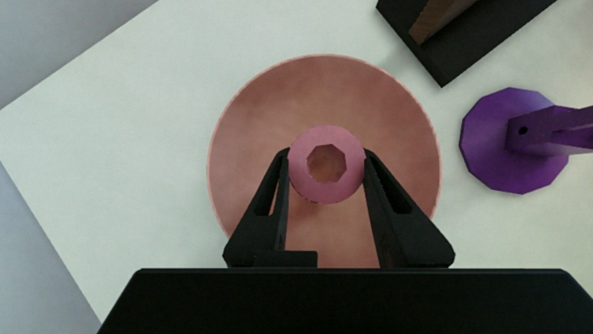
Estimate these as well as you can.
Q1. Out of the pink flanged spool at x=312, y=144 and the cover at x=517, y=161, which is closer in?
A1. pink flanged spool

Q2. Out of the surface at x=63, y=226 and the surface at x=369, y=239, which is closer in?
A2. surface at x=369, y=239

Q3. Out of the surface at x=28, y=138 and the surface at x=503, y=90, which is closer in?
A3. surface at x=503, y=90

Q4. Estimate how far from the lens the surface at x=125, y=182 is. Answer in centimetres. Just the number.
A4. 21.1

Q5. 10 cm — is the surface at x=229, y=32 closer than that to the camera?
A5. No.

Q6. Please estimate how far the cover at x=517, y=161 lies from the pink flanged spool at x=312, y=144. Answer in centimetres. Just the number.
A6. 19.6

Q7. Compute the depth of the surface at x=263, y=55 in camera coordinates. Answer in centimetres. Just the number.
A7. 20.7

